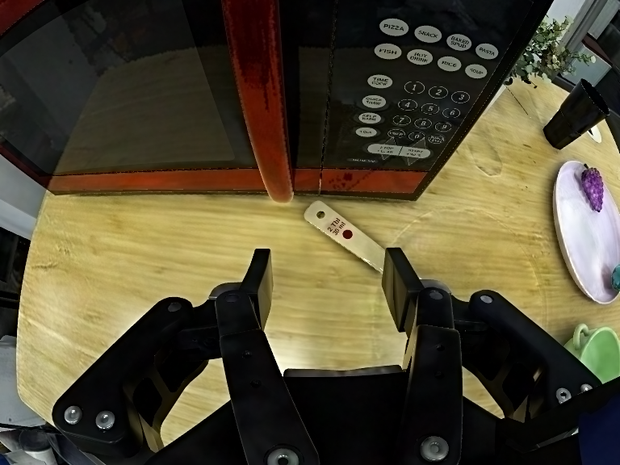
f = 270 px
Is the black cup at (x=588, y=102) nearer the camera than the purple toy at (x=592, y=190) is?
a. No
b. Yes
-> b.
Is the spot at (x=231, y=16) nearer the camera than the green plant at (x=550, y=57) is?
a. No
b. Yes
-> b.
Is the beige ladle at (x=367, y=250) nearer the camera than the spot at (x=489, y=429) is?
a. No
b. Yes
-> a.
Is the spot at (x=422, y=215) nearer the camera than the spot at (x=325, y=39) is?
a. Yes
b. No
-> b.
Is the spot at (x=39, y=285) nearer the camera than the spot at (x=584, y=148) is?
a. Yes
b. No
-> a.
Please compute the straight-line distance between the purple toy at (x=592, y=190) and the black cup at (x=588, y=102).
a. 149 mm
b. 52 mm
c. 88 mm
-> a.
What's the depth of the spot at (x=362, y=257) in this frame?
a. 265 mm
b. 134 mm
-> a.
